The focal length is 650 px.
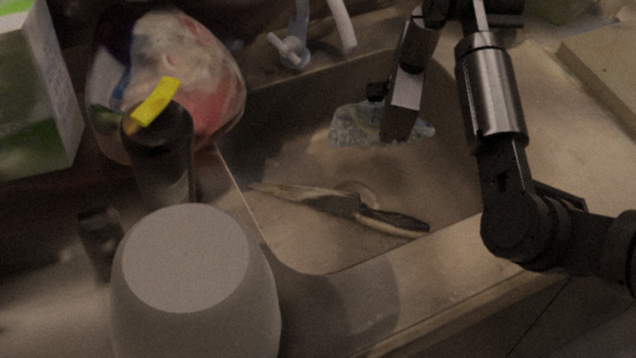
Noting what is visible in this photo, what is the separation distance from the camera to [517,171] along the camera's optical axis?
0.704 m

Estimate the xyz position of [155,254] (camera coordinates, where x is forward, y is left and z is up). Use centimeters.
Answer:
(62.5, 15.7, -7.3)

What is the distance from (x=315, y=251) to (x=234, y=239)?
436 millimetres

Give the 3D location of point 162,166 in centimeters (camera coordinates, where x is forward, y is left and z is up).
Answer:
(77.7, 18.7, 1.4)

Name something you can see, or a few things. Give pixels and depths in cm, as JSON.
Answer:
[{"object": "knife", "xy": [317, 195], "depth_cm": 112.7}, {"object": "faucet", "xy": [294, 54], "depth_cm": 101.9}, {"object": "black bottle", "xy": [147, 123], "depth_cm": 73.9}]

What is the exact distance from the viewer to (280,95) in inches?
42.94

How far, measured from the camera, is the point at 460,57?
789mm

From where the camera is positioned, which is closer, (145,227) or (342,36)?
(145,227)

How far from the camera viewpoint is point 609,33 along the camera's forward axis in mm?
1163

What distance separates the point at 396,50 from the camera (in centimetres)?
102.6

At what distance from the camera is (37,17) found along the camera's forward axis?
77.5 centimetres

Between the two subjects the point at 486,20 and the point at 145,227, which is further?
the point at 486,20

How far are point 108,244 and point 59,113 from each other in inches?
8.73

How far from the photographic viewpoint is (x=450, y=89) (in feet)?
3.688

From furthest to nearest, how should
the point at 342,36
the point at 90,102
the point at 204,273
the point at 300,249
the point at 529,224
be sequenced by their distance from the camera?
1. the point at 300,249
2. the point at 342,36
3. the point at 90,102
4. the point at 529,224
5. the point at 204,273

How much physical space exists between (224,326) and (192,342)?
3.3cm

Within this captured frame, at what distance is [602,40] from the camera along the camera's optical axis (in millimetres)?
1150

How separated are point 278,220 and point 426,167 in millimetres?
295
